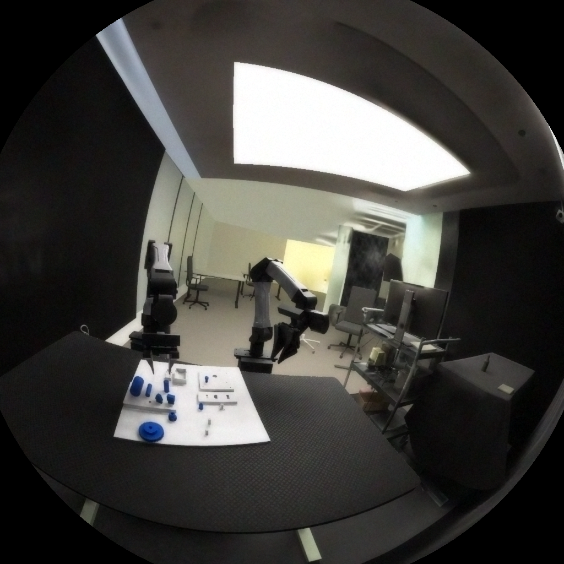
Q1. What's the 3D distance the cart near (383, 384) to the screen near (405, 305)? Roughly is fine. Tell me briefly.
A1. Straight-line distance, the cart near (383, 384) to the screen near (405, 305): 65cm.

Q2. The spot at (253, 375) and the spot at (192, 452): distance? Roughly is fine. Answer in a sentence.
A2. The spot at (192, 452) lies at a distance from the spot at (253, 375) of about 43cm.

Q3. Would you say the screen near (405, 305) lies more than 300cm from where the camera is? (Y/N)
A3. N.

